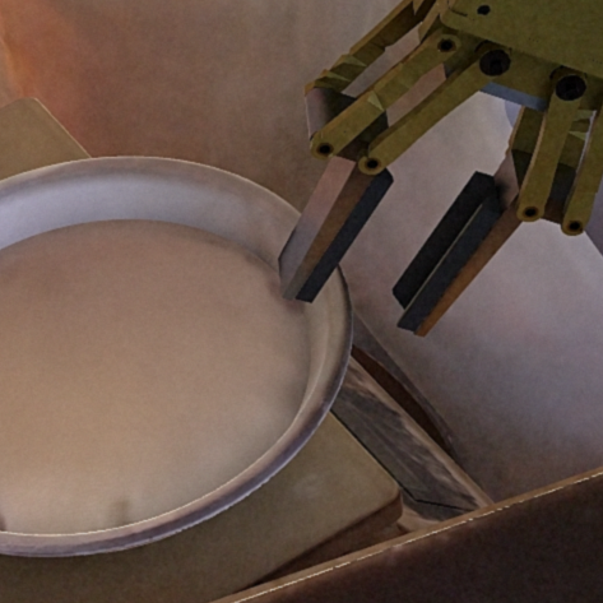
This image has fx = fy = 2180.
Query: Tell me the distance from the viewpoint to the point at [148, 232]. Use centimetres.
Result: roughly 90 cm
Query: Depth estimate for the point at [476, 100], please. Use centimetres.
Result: roughly 110 cm
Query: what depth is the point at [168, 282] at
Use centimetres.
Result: roughly 88 cm
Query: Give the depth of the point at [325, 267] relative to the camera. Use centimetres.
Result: roughly 80 cm
